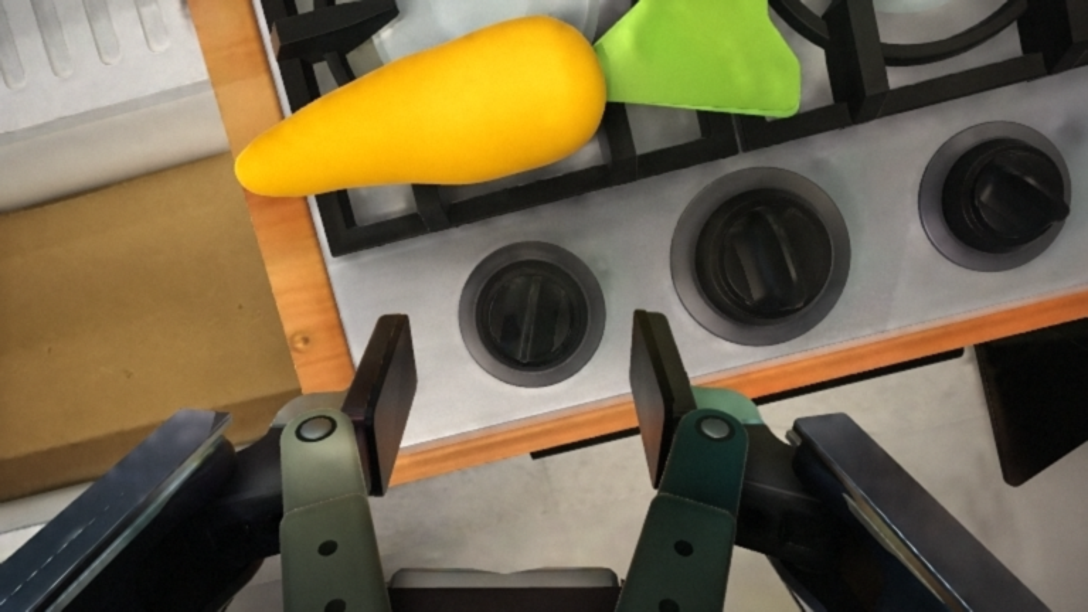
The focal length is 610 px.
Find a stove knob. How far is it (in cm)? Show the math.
Pixel: (536, 293)
Endpoints: (491, 275), (571, 355)
Size in pixels = sqrt((571 - 491)^2 + (355 - 275)^2) = 113 px
True size: about 3.8 cm
Depth = focal length * true size / size in pixels = 610 * 3.8 / 113 = 20.5 cm
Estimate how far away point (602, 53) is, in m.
0.172
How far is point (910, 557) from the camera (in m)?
0.081
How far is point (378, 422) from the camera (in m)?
0.117
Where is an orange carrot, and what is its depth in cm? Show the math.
Pixel: (497, 128)
Endpoints: (239, 155), (783, 39)
Size in pixels = sqrt((783 - 239)^2 + (155 - 39)^2) = 556 px
True size: about 14.7 cm
Depth = focal length * true size / size in pixels = 610 * 14.7 / 556 = 16.1 cm
